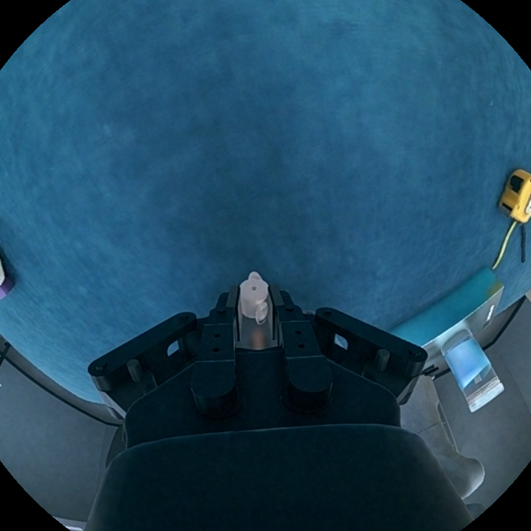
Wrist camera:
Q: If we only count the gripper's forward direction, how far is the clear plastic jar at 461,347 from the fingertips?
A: about 0.016 m
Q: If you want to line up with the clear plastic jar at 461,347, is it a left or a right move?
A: right
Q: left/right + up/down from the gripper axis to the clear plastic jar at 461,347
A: right by 0.272 m, down by 0.098 m
